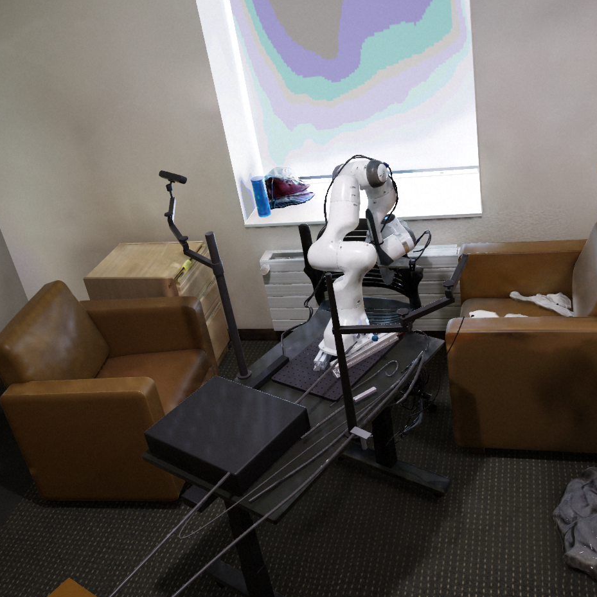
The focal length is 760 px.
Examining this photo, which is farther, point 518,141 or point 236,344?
point 518,141

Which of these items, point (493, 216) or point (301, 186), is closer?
point (493, 216)

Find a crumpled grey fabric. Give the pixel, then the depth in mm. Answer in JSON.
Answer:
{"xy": [586, 517], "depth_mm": 2890}

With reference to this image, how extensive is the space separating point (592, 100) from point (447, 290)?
1.612 meters

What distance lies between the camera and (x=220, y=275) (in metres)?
2.674

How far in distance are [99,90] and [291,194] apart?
44.86 inches

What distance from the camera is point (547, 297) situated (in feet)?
11.595

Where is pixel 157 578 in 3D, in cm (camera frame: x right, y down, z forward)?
(-56.7, 112.8, 306.9)

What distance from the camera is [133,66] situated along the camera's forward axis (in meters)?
3.788

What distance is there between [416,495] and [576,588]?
2.414 feet

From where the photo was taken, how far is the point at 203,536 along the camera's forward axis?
3227 mm

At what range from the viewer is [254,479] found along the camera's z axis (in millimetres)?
2371

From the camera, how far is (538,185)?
3598mm

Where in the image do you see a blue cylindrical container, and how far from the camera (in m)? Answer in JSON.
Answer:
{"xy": [263, 201], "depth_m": 4.089}

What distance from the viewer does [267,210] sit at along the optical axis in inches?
162.31

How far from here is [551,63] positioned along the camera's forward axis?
3302 mm

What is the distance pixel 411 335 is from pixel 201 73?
1.730 meters

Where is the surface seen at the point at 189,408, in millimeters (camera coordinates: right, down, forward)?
(-378, 380, 2627)

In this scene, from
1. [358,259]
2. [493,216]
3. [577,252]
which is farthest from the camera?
[493,216]
